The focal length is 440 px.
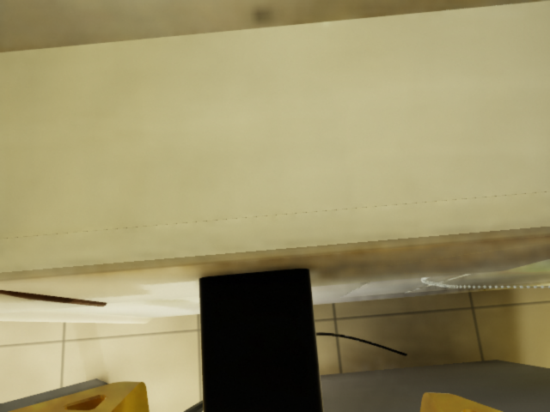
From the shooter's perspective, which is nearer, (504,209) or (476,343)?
(504,209)

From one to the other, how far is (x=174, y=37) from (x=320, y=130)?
3.3 centimetres

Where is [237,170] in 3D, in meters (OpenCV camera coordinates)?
(-0.006, -0.006, 0.076)

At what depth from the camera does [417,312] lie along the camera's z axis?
4.179 feet

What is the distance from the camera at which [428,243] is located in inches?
2.81

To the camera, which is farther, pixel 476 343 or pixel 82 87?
pixel 476 343

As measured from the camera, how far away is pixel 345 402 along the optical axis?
0.770 meters

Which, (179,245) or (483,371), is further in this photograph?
(483,371)

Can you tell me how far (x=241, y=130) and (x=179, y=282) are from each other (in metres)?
0.038

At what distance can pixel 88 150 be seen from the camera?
7.8 cm

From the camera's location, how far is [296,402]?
79 millimetres

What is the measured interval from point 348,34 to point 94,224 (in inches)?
2.25

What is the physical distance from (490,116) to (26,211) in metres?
0.082

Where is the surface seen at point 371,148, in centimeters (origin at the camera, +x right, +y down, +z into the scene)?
(1.7, -1.0, 7.6)

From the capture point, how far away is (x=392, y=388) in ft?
2.866

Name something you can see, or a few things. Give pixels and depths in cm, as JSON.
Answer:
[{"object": "roller window blind", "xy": [423, 279], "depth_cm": 35.4}]

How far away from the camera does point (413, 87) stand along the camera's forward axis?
0.079m

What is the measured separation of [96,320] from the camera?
3.091 ft
